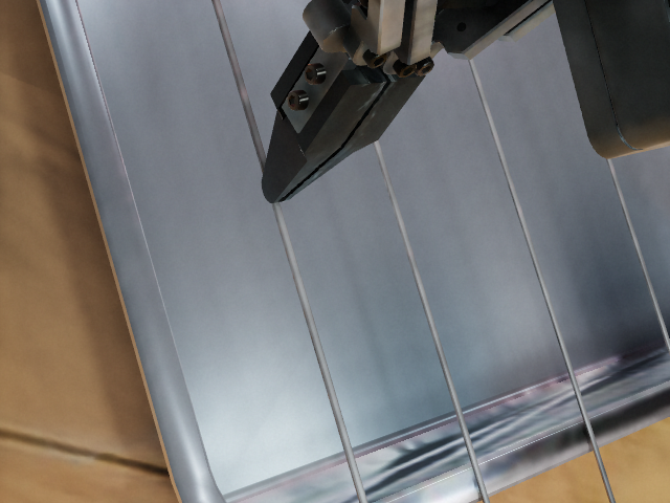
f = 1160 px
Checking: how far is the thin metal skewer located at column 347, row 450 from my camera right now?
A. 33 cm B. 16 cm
A
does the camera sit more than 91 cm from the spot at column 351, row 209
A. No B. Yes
A
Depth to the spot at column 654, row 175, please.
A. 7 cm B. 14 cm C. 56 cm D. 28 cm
C
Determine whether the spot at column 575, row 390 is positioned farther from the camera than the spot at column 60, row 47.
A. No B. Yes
B
